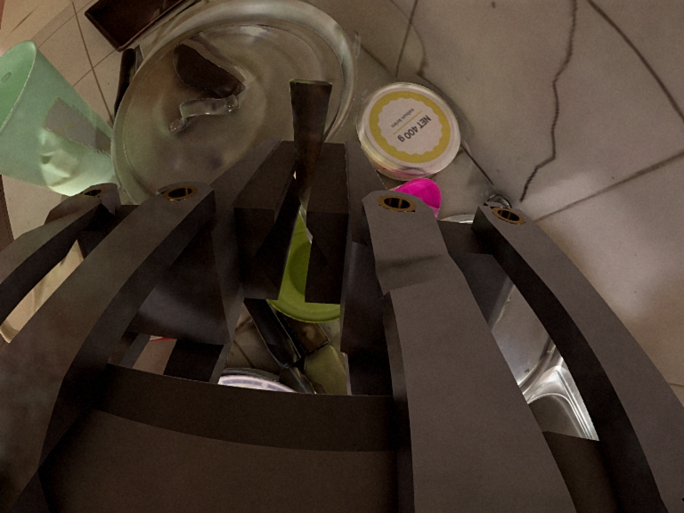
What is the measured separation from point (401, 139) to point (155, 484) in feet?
1.13

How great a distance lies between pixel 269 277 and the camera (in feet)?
0.21

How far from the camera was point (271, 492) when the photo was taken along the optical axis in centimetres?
1.7

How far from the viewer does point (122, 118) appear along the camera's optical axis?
9.51 inches

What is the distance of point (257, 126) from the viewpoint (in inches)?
9.05

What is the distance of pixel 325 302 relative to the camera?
0.07 metres

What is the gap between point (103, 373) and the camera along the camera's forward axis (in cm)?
2.3

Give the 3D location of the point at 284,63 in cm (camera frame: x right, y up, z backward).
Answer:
(-4.9, 16.5, -24.0)

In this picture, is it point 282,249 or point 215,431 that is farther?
point 282,249

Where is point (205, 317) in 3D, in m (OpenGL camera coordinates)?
(-0.024, -0.011, -0.053)

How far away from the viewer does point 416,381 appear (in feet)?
0.07

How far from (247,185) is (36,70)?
0.946ft

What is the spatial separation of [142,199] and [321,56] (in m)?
0.20

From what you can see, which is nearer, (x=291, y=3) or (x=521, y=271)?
(x=521, y=271)

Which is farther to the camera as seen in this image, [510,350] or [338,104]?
[510,350]

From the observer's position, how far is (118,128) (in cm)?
24.0

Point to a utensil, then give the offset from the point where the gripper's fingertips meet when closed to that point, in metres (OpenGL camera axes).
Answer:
(313, 101), offset (0.004, 0.007, 0.039)

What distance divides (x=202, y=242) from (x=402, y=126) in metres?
0.32
